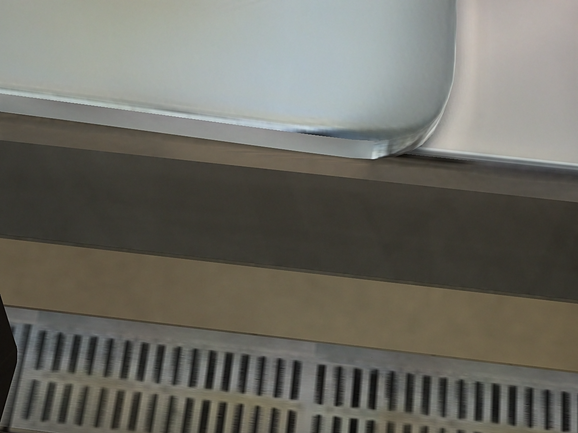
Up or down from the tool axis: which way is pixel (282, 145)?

Move down.

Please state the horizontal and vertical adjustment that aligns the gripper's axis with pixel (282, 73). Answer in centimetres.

Shift 1.0 cm left and 2.9 cm down.

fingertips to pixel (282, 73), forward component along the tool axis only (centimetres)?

18.3 cm or so.

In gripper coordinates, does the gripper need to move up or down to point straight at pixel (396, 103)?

You'd move down.

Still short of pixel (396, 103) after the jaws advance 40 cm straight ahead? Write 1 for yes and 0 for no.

0

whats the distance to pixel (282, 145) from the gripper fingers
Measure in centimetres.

The fingertips are 18.8 cm from pixel (282, 145).

